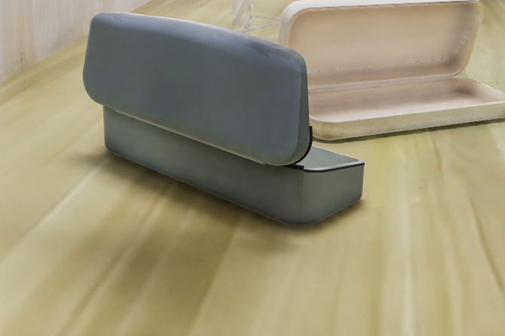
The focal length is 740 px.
[request] In the real world, how long is the grey glasses case at (162, 98)?
[A] 6.6 inches
[B] 10.0 inches
[C] 15.1 inches
[D] 22.9 inches
[reply] [A] 6.6 inches
[request] What distance separates the grey glasses case at (162, 98) from the camera?
[A] 64.9 inches
[B] 15.0 inches
[C] 31.2 inches
[D] 7.2 inches
[reply] [B] 15.0 inches
[request] How far is the cream glasses case at (383, 80) from the grey glasses case at (162, 98)?
[A] 8.7 inches
[B] 5.0 inches
[reply] [A] 8.7 inches
